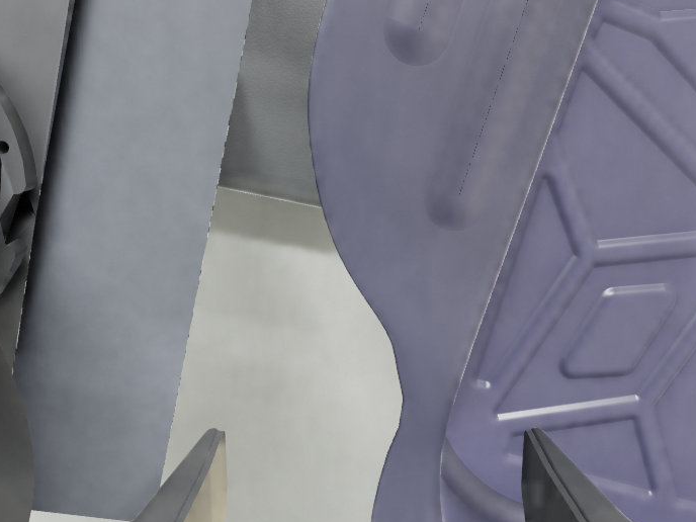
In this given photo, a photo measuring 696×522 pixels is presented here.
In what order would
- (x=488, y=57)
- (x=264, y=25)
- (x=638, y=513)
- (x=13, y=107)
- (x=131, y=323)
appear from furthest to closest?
(x=264, y=25), (x=638, y=513), (x=131, y=323), (x=13, y=107), (x=488, y=57)

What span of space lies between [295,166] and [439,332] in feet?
2.16

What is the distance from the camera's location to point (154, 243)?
16.9 cm

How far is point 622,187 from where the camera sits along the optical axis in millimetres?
180

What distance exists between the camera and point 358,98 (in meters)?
0.11

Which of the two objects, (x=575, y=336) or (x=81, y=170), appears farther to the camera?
(x=575, y=336)

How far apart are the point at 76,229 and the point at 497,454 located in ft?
0.37

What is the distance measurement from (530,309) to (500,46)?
3.40 inches

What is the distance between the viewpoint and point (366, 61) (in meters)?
0.11

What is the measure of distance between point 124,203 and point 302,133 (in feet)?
1.99

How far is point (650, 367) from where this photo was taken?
0.19 metres

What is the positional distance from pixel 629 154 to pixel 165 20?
0.11m

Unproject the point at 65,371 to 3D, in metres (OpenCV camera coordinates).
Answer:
(-0.064, 0.025, 0.172)

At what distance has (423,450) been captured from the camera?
0.402ft

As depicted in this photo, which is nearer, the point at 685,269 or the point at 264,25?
the point at 685,269

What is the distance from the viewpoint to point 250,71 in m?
0.74

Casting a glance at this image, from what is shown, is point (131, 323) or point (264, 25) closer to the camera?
point (131, 323)

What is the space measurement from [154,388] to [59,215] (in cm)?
4.5

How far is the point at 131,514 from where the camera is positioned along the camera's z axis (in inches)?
7.10

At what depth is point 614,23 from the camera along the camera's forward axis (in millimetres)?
172

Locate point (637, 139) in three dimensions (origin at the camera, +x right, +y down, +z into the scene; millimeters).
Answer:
(69, -29, 178)

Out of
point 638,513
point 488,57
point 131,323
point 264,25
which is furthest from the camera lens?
point 264,25

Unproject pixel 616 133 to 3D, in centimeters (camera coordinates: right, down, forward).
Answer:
(6.3, -3.0, 17.7)
